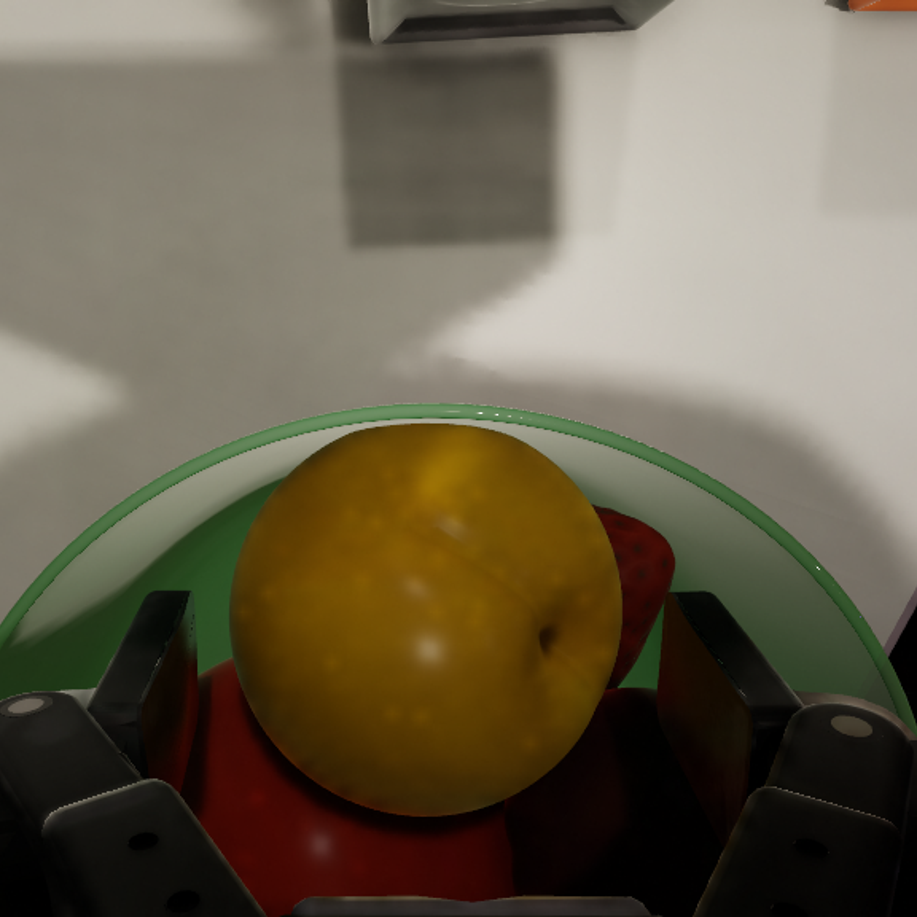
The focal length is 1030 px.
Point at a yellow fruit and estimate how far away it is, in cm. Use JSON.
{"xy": [479, 585], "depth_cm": 13.6}
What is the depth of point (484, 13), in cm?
20.0
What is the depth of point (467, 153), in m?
0.213
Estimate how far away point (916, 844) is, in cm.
10.3
